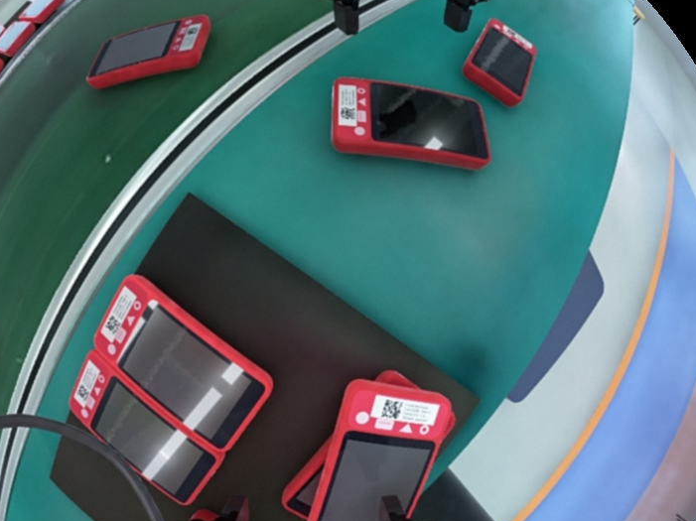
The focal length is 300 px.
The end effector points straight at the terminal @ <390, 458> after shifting 4.3 centimetres right and 2.0 centimetres up.
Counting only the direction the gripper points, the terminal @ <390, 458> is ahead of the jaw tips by 1.8 centimetres.
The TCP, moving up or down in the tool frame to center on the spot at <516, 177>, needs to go 21.4 centimetres up.
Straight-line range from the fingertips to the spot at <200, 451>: 8.3 centimetres.
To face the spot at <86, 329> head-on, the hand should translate 18.6 centimetres left and 8.5 centimetres up.
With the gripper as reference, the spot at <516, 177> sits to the right.
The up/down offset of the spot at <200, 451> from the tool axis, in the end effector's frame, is 1.2 centimetres up.
